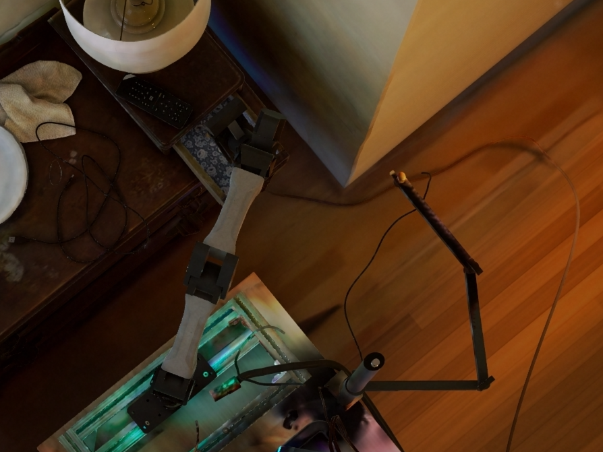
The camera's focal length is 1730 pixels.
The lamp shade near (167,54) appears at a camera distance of 3.32 m.
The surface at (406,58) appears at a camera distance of 3.36 m.
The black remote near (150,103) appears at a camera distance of 3.67 m.
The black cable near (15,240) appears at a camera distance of 3.75 m.
